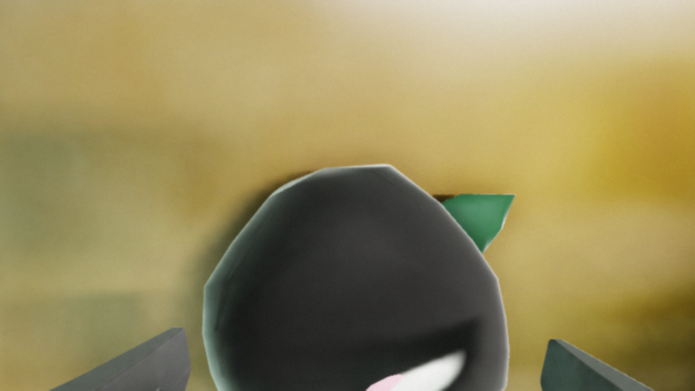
1. What's the distance between the gripper's fingertips and the spot at (664, 276) in millimeters? Leave out the unit.
127
2. How much does the wrist need to advance for the fingertips to be even with the spot at (644, 378) in millimeters? Leave out the unit.
55
3. what sideways move puts the gripper in line with the spot at (673, 357) in millimeters? Leave out the unit. Count right as positive.
126
4. Identify whether the spot at (644, 378) is left or right of the gripper in the image.
right
5. Would moving the gripper 29 mm in its pointing direction leave it still before the spot at (673, 357)?
Yes.
